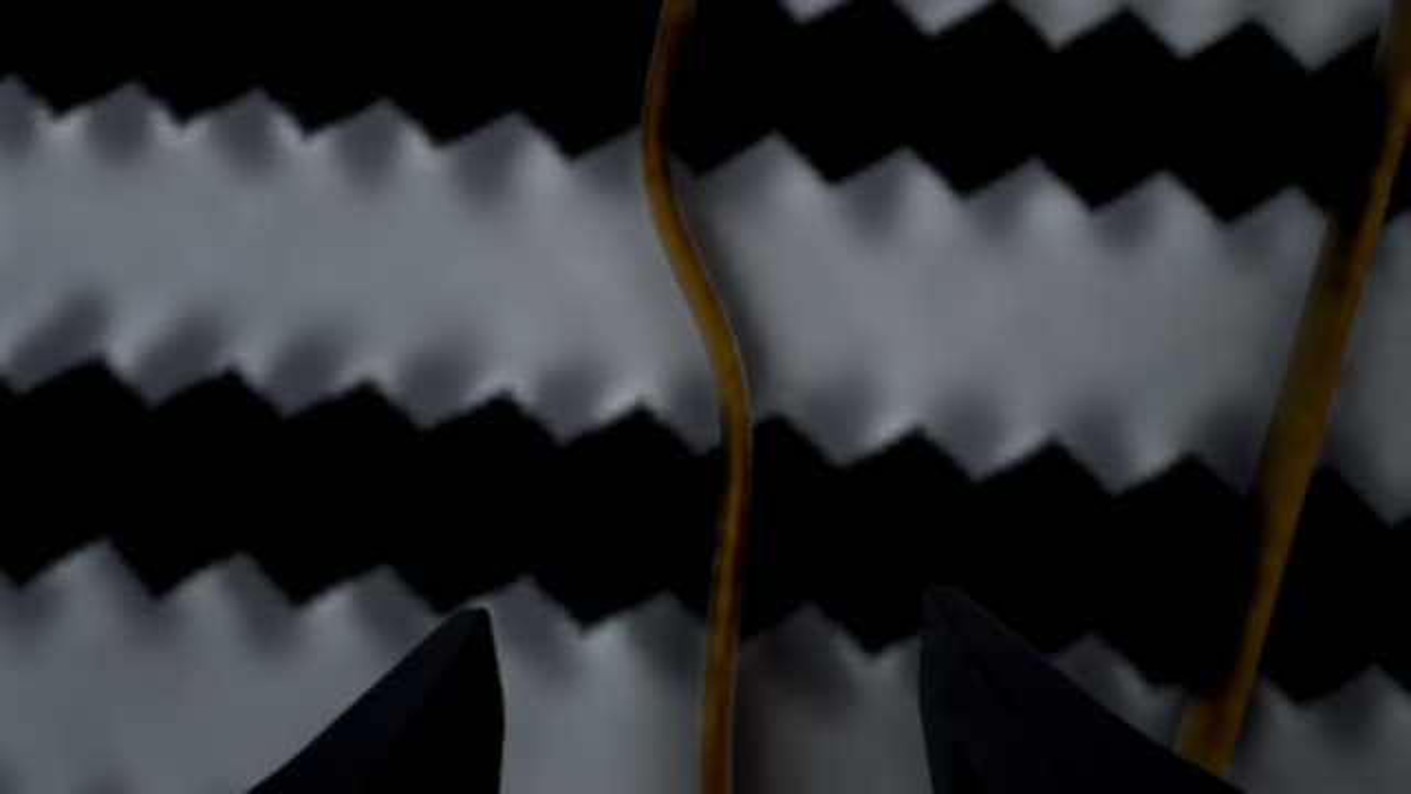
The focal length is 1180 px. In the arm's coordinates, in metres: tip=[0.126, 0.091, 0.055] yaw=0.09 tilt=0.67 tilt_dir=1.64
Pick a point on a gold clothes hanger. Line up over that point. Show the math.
Gold clothes hanger: at (1237, 607)
Spot straight below the gripper: (707, 632)
Gap right in the picture ≈ 0.065 m
Gap up in the picture ≈ -0.001 m
Picture right, in the arm's axes = (cos(yaw), sin(yaw)) = (cos(0.09), sin(0.09)) = (0.996, 0.090)
Picture up, in the arm's axes = (-sin(yaw), cos(yaw)) = (-0.090, 0.996)
Move = gap right × picture right + gap up × picture up = 0.065 × (0.996, 0.090) + (-0.001) × (-0.090, 0.996) = (0.065, 0.005) m
New position = tip + move = (0.126, 0.091) + (0.065, 0.005) = (0.191, 0.096) m
Length of the move = √(0.065² + 0.005²) = 0.065 m
Lined up already (within 0.02 m)? 0.065 ≥ 0.02, so no
